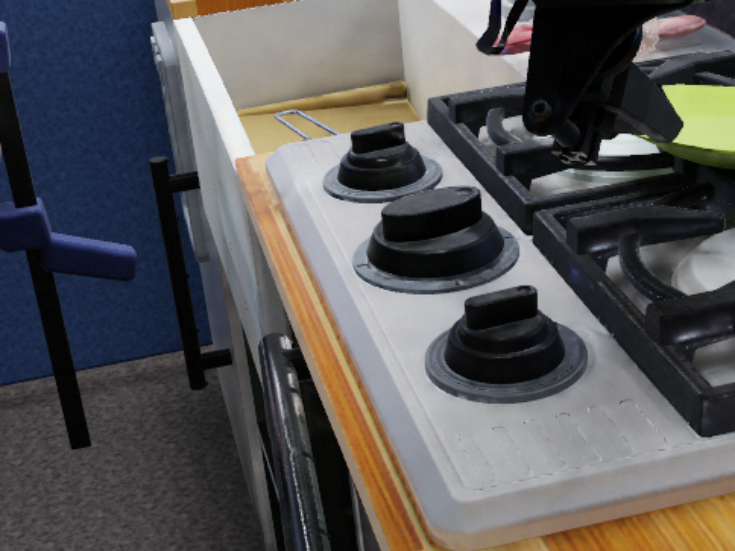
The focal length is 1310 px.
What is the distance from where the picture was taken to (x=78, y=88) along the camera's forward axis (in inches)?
52.43

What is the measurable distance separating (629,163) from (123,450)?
0.976m

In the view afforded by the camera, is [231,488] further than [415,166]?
Yes

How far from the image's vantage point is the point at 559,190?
50.9cm

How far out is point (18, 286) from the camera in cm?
140.6

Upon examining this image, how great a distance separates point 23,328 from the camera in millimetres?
1428

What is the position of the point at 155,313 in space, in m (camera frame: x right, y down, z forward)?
(-0.237, 0.042, 1.457)

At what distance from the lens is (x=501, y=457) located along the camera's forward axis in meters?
0.353

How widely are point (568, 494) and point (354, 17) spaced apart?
63.7cm

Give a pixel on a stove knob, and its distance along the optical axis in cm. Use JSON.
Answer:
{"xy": [498, 330], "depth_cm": 38.6}

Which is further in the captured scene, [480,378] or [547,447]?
[480,378]

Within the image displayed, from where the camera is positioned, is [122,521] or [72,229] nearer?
[122,521]

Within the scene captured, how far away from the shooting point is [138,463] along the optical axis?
134.5 centimetres

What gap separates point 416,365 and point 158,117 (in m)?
1.010

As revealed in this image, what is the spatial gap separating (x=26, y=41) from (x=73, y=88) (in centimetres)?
6.7

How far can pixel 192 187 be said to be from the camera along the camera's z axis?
0.999 m

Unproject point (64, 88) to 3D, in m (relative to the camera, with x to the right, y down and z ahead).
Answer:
(-0.310, -0.191, 1.328)

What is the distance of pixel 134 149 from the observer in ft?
4.502
